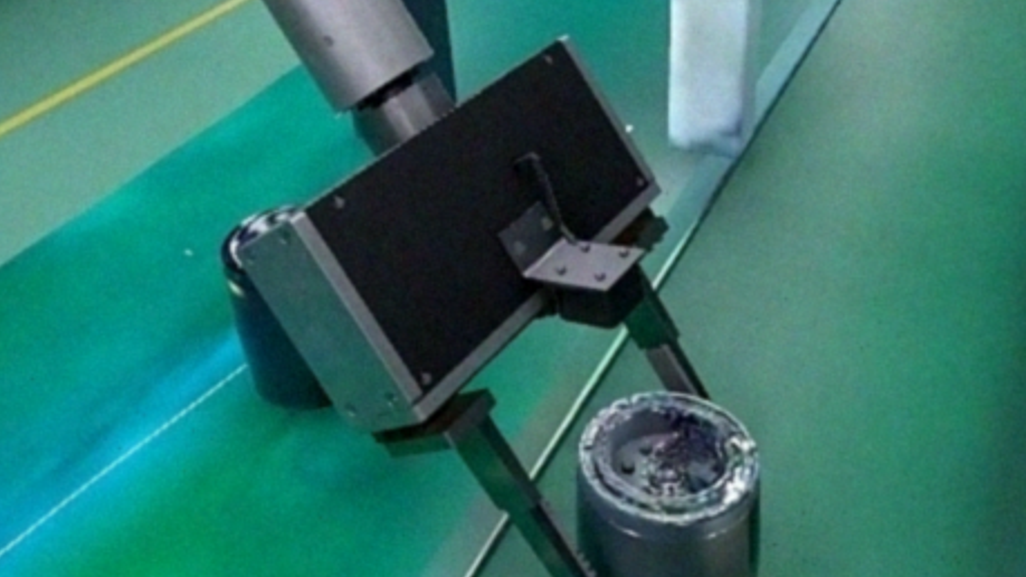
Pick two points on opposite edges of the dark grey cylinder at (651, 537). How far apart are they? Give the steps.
Real size ≈ 6.7 cm
Endpoints: (576, 537), (759, 537)
Size in the image = 759 - 576 = 183 px
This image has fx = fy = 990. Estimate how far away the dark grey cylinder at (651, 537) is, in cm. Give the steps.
Distance from the camera = focal length * real size / size in the image = 990 * 6.7 / 183 = 36.2 cm
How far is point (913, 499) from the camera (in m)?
0.447
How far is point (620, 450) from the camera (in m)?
0.388
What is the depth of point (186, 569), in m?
0.451
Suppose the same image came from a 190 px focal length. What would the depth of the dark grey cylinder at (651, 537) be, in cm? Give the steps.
Distance from the camera = focal length * real size / size in the image = 190 * 6.7 / 183 = 7.0 cm
